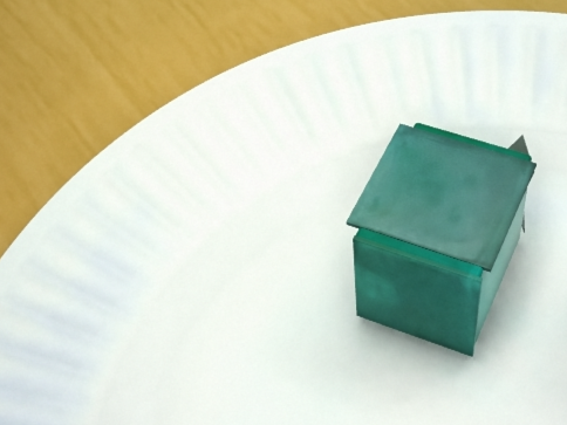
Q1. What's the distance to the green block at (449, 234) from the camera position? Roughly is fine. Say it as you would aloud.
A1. Twenty centimetres.

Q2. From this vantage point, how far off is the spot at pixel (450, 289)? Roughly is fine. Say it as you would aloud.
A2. Twenty centimetres.

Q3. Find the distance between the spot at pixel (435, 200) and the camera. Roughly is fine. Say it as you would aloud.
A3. Twenty-one centimetres.

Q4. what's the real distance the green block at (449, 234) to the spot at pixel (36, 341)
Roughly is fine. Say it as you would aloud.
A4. Nine centimetres.

